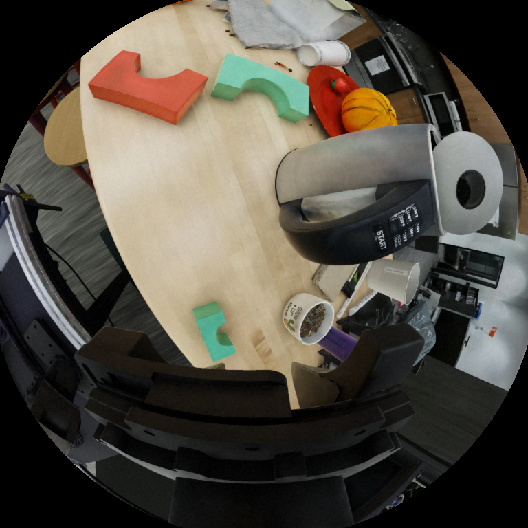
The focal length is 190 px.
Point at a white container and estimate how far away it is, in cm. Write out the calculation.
Position in the image: (314, 312)
Opposite edges: (291, 333), (324, 300)
Size in the image = √((324 − 291)² + (333 − 300)²) = 47 px
Real size ≈ 7.6 cm
Depth = focal length × real size / size in the image = 190 × 7.6 / 47 = 30.7 cm
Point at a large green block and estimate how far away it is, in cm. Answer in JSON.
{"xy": [236, 78], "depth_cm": 17.0}
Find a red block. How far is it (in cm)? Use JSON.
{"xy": [173, 96], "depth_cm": 14.6}
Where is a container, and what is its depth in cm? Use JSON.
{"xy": [396, 278], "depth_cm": 35.3}
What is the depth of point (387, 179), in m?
0.13
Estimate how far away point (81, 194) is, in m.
0.72
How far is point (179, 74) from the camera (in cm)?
13.7
